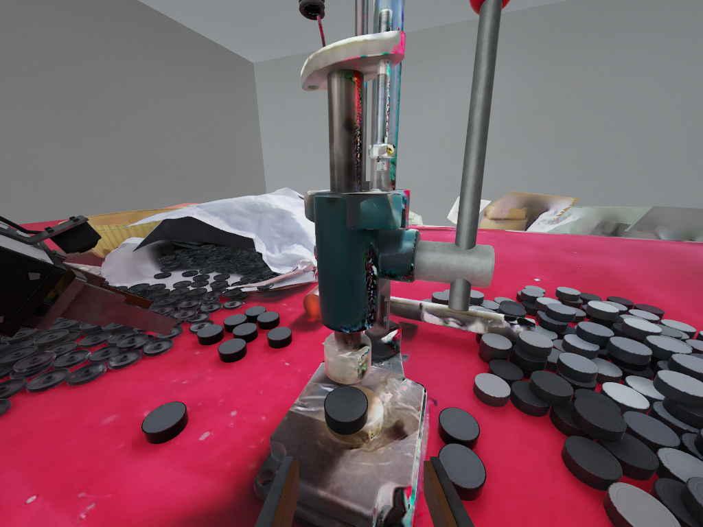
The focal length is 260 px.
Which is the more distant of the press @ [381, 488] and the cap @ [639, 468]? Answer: The cap is further away.
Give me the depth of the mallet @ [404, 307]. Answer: 39.6 centimeters.
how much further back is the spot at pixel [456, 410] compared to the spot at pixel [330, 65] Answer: Roughly 11.1 centimeters farther from the camera.
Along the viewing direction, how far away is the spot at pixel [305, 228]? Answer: The spot at pixel [305, 228] sits about 60.8 centimeters away.
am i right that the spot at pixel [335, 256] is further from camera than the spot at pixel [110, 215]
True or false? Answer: false
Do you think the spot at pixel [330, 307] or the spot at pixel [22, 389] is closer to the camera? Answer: The spot at pixel [330, 307] is closer to the camera.
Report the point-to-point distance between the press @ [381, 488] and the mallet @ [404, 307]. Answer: Approximately 24.5 centimeters.
